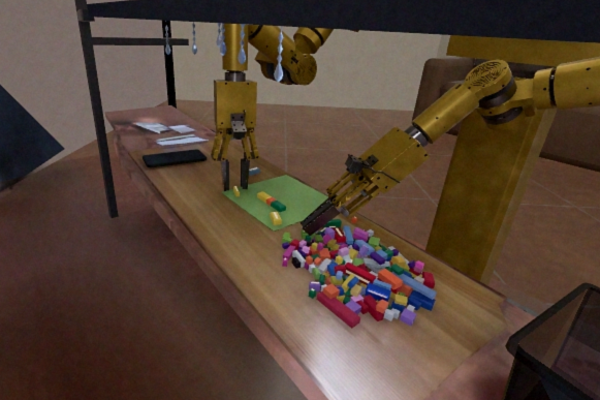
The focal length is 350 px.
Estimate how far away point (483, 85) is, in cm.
54.4
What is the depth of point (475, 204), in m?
0.898
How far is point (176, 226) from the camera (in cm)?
66.7
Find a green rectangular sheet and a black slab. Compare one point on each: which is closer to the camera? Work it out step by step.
Green rectangular sheet: pixel (290, 191), depth ~ 81.2 cm
Black slab: pixel (168, 158), depth ~ 93.7 cm
Comparison: 81.2 < 93.7
Closer: green rectangular sheet
